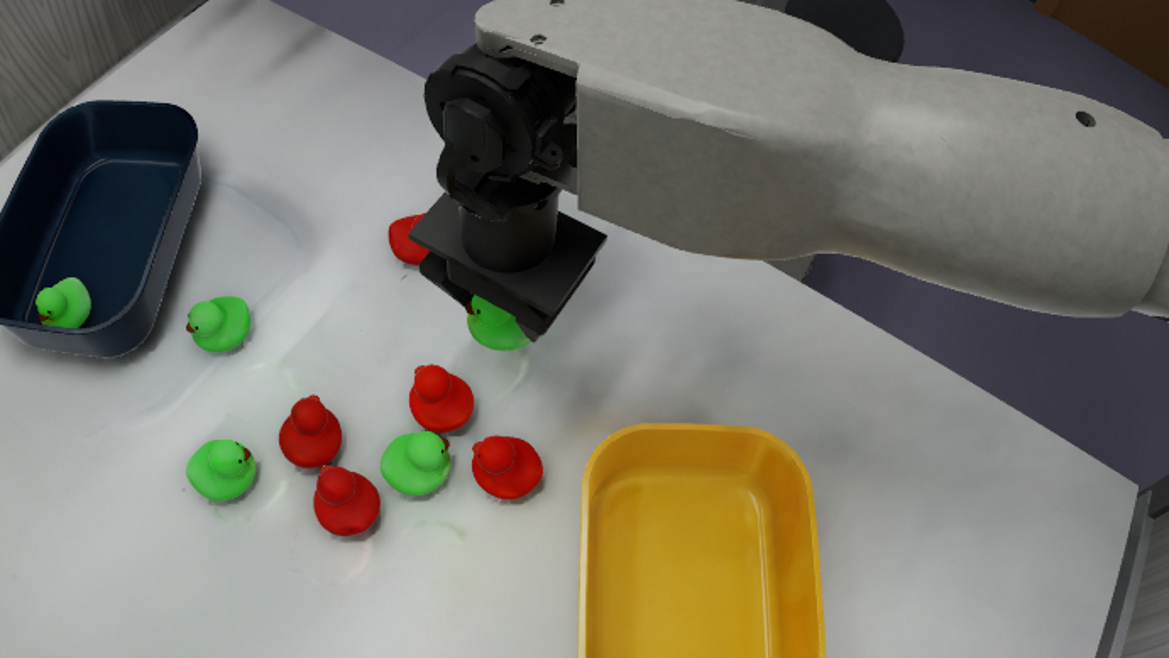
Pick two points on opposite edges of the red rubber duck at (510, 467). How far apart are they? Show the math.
Real span ≈ 5.1 cm
Endpoints: (472, 467), (543, 467)
Span in the image = 543 - 472 = 71 px
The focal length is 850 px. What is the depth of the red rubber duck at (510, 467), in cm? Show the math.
Distance from the camera = focal length * real span / span in the image = 850 * 5.1 / 71 = 61.1 cm
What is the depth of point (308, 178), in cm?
76.4
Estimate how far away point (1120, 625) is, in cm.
58.8
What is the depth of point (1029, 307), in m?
0.34
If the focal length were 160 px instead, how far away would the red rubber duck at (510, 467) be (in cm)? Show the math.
Distance from the camera = focal length * real span / span in the image = 160 * 5.1 / 71 = 11.5 cm
